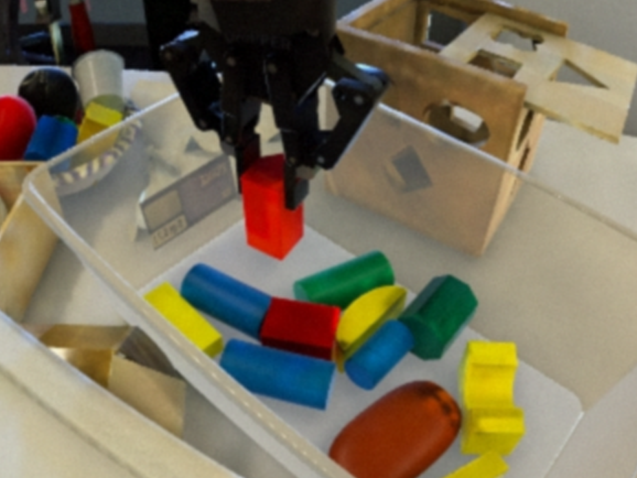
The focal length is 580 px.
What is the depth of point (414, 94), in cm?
36.7
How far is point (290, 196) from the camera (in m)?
0.353
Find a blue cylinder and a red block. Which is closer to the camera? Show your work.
Blue cylinder: at (279, 381), depth ≈ 31.0 cm
Red block: at (268, 204), depth ≈ 35.8 cm
Depths: 31.0 < 35.8
Closer: blue cylinder
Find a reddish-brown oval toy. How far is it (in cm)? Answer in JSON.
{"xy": [379, 442], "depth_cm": 28.7}
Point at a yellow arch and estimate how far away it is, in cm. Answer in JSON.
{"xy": [482, 407], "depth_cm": 29.1}
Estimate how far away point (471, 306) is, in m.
0.346
